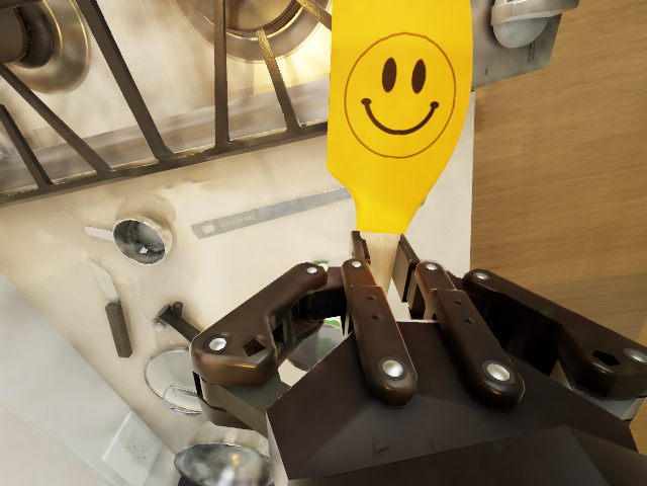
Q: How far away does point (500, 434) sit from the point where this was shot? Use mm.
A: Around 64 mm.
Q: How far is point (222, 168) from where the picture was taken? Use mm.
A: Somewhere near 332 mm.
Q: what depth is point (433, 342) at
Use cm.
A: I'd estimate 8.9 cm.
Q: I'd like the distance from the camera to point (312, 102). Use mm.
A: Estimated at 300 mm.
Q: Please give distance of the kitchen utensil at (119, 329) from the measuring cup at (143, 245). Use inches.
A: ~6.5 in
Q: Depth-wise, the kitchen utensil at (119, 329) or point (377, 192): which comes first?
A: Closer: point (377, 192)
